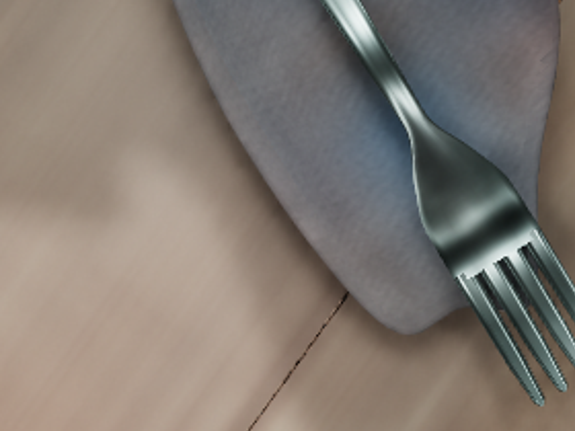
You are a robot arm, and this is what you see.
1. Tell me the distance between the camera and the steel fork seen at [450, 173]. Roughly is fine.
The camera is 36cm from the steel fork seen at [450, 173].
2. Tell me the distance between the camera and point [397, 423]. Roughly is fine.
The camera is 38cm from point [397, 423].
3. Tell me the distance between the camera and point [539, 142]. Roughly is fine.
The camera is 37cm from point [539, 142].
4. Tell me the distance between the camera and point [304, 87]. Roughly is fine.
The camera is 37cm from point [304, 87].
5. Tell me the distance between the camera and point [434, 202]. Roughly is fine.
The camera is 36cm from point [434, 202].
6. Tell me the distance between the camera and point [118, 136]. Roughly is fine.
The camera is 39cm from point [118, 136].
